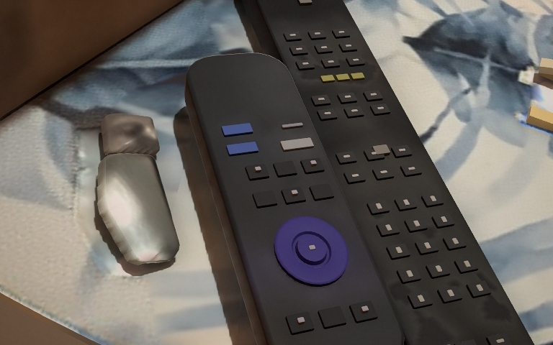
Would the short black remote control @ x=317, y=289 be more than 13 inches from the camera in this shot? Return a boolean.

false

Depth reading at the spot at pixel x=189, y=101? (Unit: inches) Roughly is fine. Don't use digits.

eleven inches

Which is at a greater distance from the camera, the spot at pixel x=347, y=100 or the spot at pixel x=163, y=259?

the spot at pixel x=347, y=100

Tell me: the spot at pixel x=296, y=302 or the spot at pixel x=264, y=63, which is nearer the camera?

the spot at pixel x=296, y=302

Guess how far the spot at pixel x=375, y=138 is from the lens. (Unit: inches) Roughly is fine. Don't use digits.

eleven inches

